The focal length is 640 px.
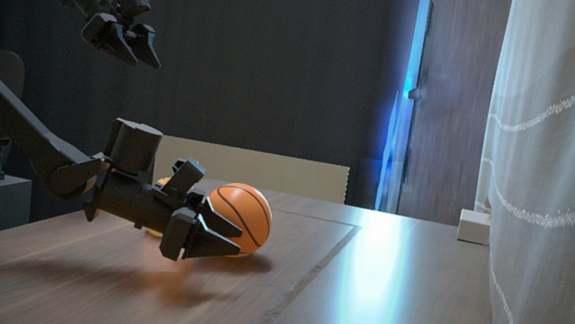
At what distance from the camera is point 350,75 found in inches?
107.68

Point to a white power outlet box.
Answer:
(476, 224)

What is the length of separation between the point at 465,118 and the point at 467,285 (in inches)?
67.28

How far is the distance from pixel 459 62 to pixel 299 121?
28.18 inches

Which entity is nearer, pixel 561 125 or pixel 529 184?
pixel 561 125

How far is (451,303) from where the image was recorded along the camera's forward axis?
94.6 cm

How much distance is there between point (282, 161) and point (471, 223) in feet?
5.014

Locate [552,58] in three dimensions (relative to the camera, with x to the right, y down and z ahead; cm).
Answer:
(28.1, -11.0, 67.8)

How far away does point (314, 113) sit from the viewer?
2796 millimetres

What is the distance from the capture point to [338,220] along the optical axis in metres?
1.415

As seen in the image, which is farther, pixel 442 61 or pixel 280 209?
pixel 442 61

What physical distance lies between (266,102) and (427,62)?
0.717 metres

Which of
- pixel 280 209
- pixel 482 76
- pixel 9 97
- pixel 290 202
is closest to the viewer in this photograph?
pixel 9 97

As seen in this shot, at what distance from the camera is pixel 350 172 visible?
276.5 cm

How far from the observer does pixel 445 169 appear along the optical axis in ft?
8.854

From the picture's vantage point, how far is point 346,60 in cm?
273.6

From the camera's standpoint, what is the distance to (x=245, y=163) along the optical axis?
2.880 m

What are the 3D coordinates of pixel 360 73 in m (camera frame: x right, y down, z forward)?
(0.310, -0.374, 2.722)
